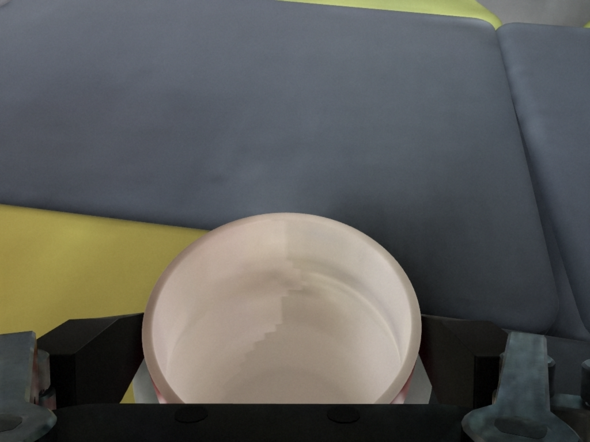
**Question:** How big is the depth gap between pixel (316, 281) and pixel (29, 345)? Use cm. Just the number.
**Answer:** 11.9

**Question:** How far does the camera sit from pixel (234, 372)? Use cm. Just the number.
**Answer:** 22.1

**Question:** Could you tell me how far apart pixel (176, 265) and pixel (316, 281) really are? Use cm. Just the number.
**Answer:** 6.0

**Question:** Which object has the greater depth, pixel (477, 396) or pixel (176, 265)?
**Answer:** pixel (176, 265)

